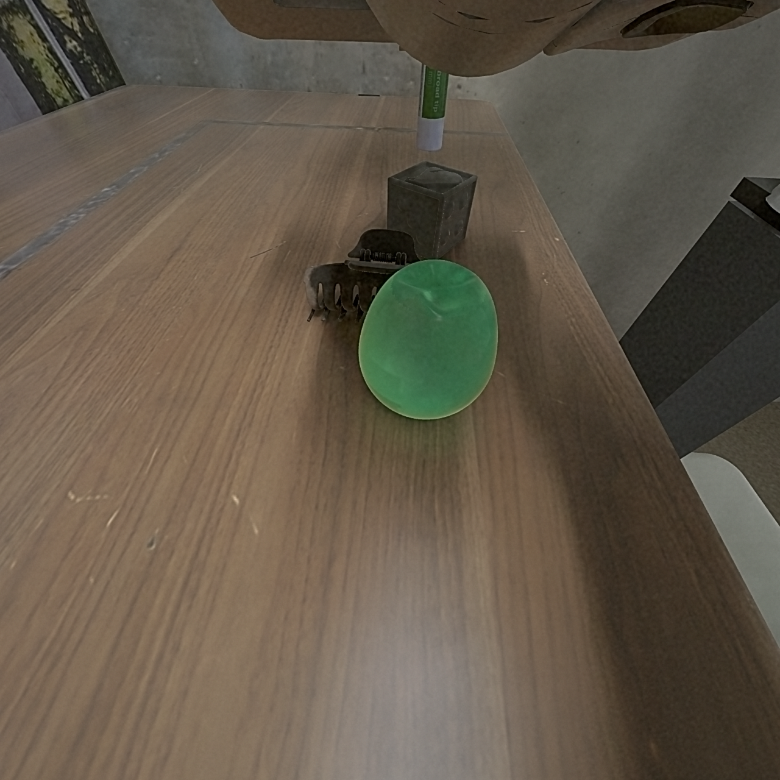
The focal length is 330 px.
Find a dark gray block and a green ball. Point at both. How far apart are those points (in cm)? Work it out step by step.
Dark gray block: pixel (414, 191), depth ≈ 25.7 cm
Green ball: pixel (450, 346), depth ≈ 13.1 cm
Difference across the image ≈ 13.8 cm
Depth difference = 25.7 - 13.1 = 12.6 cm
Total distance = √(difference across the image² + depth difference²) = √(13.8² + 12.6²) = 18.7 cm
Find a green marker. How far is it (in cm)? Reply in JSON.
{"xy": [430, 80], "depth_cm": 19.9}
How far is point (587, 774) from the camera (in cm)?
10.4
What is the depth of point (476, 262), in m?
0.286
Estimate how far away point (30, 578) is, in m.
0.133
